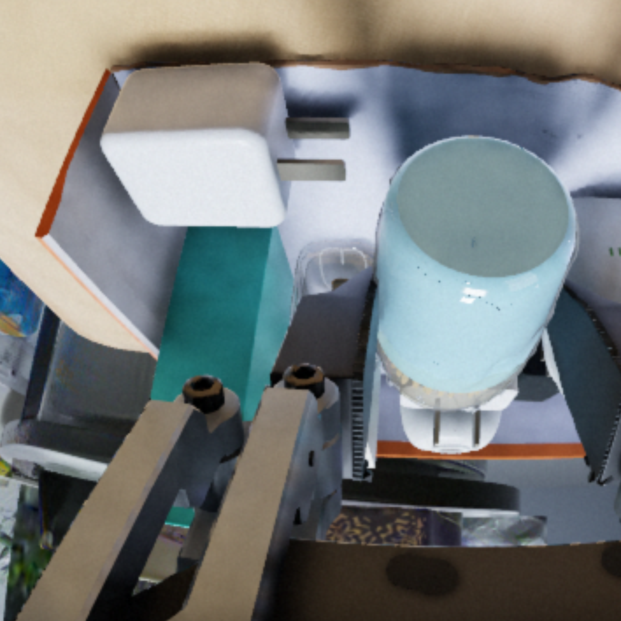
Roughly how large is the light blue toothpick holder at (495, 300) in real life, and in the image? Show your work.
True span: about 5.0 cm
Opposite edges: (423, 369), (512, 144)
Apparent span = sqrt((512 - 423)^2 + (369 - 144)^2) = 242 px
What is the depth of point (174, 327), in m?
0.153
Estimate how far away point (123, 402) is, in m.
0.504
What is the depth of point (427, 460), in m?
0.560
